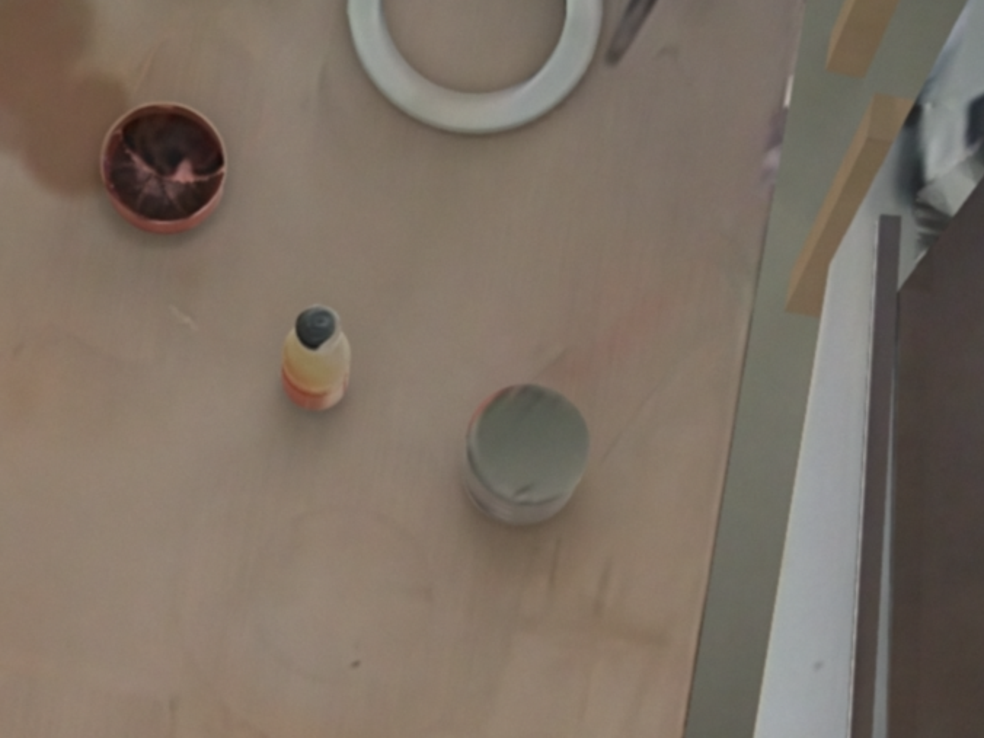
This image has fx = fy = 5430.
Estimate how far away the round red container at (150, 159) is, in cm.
449.1
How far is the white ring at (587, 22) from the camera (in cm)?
459.6
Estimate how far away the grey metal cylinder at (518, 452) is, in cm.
441.5
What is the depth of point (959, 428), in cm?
462.4
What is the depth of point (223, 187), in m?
4.557
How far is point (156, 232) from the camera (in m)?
4.552
